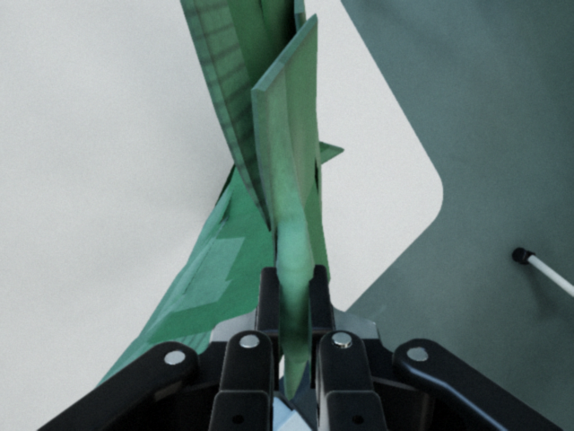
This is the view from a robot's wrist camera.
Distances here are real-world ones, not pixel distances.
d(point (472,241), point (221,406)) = 6 feet
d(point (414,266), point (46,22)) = 4 feet
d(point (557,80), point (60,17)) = 6 feet
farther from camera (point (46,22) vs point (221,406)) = point (46,22)
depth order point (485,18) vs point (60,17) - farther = point (485,18)
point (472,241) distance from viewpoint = 6 feet
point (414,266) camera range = 5 feet
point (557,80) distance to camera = 6 feet
